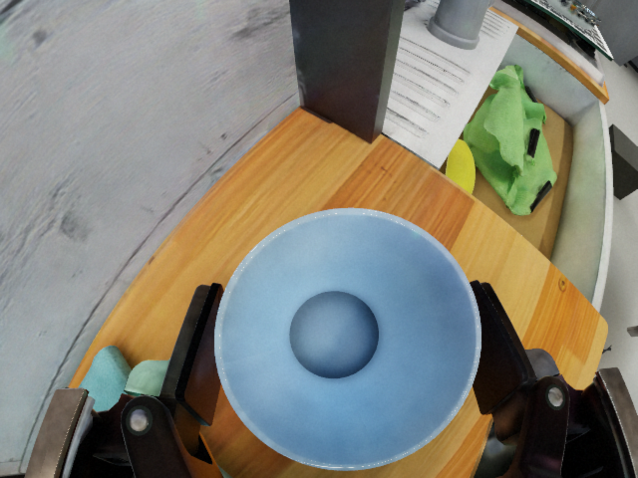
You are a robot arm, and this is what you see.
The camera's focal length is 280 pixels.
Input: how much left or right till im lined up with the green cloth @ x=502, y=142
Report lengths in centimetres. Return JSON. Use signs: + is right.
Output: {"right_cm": 15.3}
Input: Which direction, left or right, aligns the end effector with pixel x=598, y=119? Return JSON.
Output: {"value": "right"}
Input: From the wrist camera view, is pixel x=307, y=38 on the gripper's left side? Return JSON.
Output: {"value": true}
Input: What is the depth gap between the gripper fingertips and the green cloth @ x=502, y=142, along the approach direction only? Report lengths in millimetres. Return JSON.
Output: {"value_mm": 144}
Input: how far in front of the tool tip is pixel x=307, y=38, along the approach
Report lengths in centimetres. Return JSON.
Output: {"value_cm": 6.9}
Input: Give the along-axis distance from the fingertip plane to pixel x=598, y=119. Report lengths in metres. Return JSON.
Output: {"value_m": 0.176}
